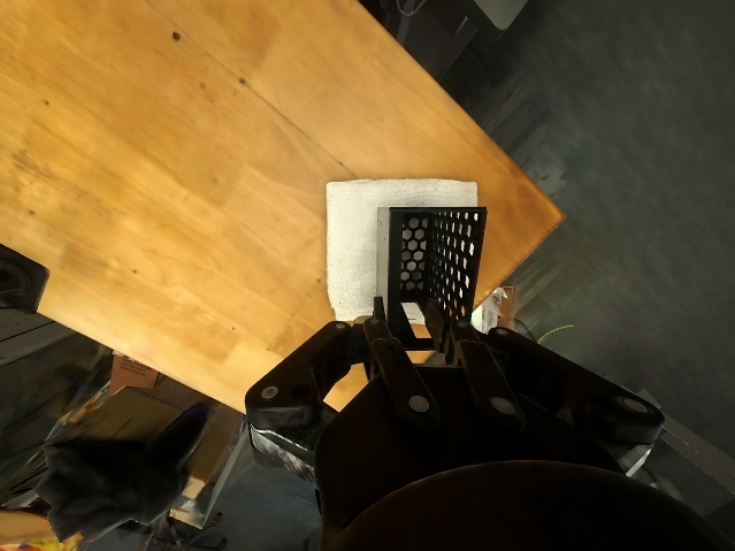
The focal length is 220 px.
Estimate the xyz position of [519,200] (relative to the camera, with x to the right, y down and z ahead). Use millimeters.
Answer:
(214, -106, 310)

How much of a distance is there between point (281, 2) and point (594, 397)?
1.365ft

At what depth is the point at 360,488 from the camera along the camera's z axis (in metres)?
0.050

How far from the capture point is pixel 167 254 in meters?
0.316

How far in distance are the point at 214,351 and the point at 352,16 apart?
497mm

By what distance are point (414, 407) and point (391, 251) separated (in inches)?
5.19

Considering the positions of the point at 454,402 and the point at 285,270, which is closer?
the point at 454,402

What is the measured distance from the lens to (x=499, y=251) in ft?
1.087

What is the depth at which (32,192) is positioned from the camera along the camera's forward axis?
0.285 metres

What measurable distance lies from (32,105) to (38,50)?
6.0 centimetres

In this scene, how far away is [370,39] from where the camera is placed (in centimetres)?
25.1

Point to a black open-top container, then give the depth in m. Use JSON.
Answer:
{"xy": [392, 280], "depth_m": 0.189}

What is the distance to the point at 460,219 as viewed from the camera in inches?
8.35

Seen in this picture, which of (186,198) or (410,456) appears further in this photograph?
(186,198)

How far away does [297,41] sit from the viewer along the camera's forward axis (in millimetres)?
249

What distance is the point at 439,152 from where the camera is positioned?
11.35 inches

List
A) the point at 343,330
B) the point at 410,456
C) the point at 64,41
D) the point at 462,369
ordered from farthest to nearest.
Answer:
the point at 64,41 → the point at 343,330 → the point at 462,369 → the point at 410,456

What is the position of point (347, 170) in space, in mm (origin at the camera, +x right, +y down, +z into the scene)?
(-27, -140, 291)
